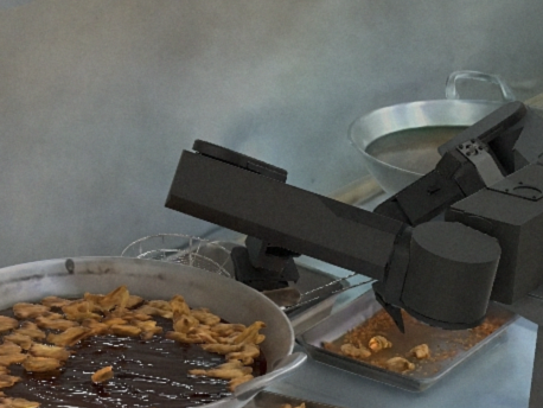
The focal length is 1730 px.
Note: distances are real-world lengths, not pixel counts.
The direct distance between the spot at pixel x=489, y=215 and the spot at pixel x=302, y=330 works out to 0.9 m.
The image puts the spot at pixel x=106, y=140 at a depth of 3.1 m.
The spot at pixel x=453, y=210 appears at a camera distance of 2.4 m.
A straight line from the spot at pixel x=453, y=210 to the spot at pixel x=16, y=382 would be 0.6 m long.
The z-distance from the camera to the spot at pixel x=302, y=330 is 3.1 m.
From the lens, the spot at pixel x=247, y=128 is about 3.4 m away.
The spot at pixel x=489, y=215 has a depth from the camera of 2.4 m.
